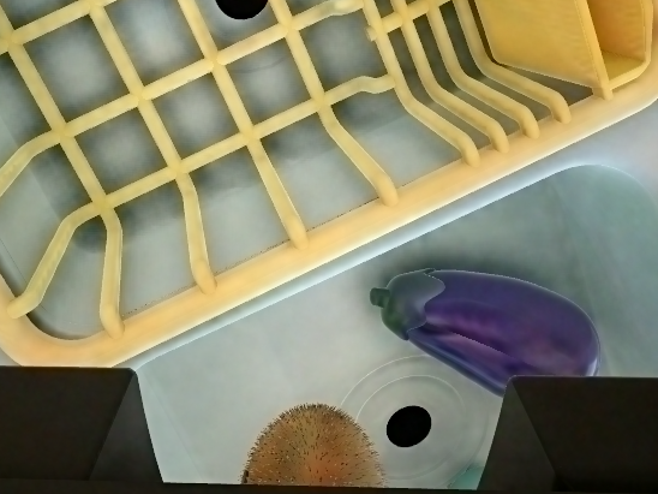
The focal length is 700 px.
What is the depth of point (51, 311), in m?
0.178
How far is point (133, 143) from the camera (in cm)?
21.8
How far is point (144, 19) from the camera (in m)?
0.209
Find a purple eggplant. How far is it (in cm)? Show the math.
Location: (440, 307)
Opposite edges: (462, 374), (510, 277)
Span in pixels = √((510 - 462)² + (374 - 277)²) = 108 px
True span ≈ 3.6 cm
Distance = focal length × true span / span in pixels = 700 × 3.6 / 108 = 23.3 cm
